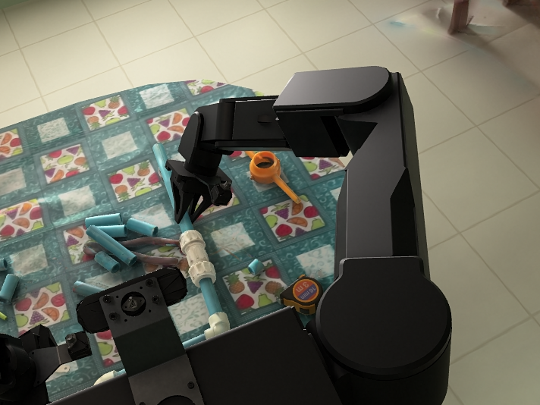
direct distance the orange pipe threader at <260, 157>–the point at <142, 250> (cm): 28
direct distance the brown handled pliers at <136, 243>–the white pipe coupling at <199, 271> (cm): 17
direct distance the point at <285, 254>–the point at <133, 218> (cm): 28
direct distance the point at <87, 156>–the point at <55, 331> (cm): 38
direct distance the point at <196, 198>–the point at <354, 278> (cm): 58
